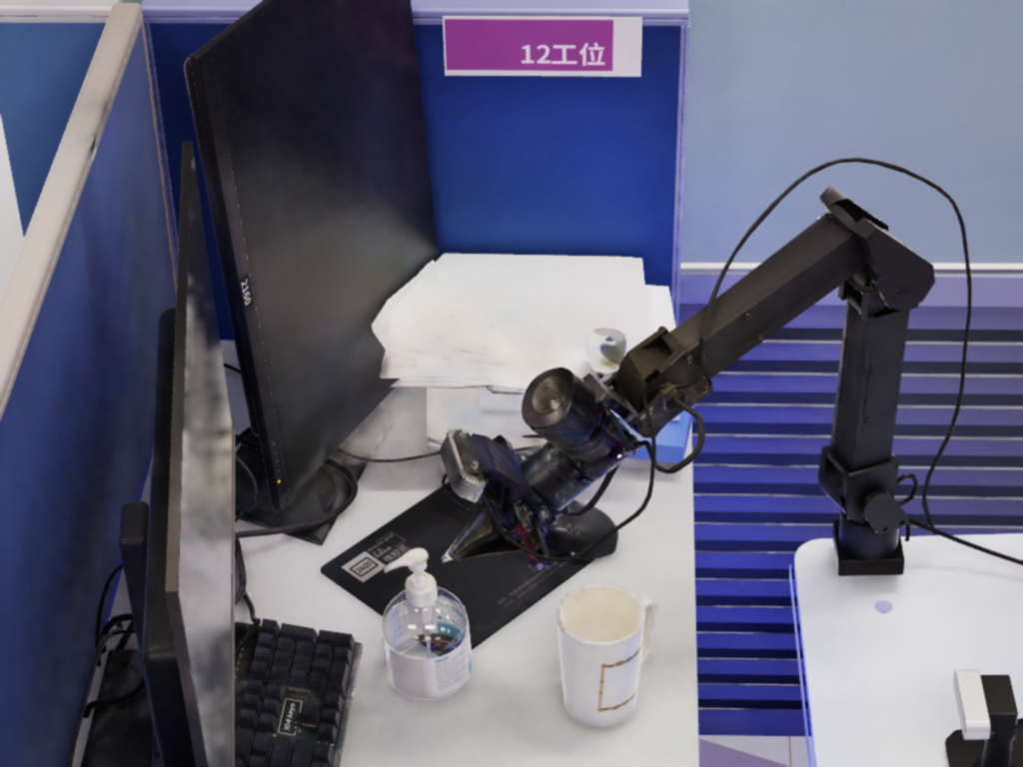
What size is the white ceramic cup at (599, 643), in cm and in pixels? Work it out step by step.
Physical size ≈ 14.0 cm
Endpoints: (584, 723), (612, 584)
Size in the image = √((612 - 584)² + (723 - 584)²) = 142 px
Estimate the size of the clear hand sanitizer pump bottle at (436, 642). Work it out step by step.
Physical size ≈ 8.6 cm
Endpoints: (383, 649), (470, 638)
Size in the image = √((470 - 383)² + (649 - 638)²) = 88 px
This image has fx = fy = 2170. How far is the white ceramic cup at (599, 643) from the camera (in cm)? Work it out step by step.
Depth = focal length × physical size / size in the image = 2170 × 14.0 / 142 = 213.9 cm
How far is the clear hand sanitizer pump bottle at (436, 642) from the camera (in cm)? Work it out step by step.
Depth = focal length × physical size / size in the image = 2170 × 8.6 / 88 = 212.1 cm
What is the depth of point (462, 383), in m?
2.322
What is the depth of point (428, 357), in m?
2.357
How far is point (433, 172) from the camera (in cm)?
246.1
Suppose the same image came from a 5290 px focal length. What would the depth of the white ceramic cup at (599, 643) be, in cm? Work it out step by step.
Depth = focal length × physical size / size in the image = 5290 × 14.0 / 142 = 521.5 cm
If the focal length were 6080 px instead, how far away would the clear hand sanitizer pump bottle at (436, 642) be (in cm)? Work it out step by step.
Depth = focal length × physical size / size in the image = 6080 × 8.6 / 88 = 594.2 cm
